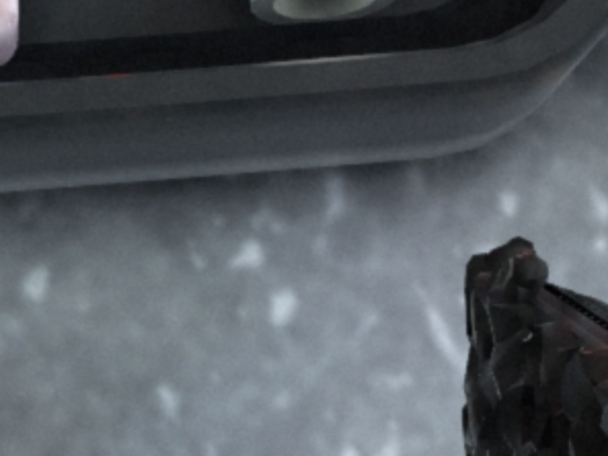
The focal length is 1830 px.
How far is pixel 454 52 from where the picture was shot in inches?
7.14

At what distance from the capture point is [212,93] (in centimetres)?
17.7

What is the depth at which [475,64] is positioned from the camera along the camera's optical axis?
0.595 ft

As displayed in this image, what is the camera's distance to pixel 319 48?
0.629 feet

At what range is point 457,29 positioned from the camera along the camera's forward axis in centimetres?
19.4

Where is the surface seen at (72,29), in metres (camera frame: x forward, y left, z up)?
(0.186, 0.024, 0.020)

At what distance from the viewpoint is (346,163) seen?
0.204 metres

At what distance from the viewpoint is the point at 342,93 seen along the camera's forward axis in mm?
179

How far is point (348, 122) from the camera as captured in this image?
0.613ft

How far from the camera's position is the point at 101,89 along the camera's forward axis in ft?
0.578
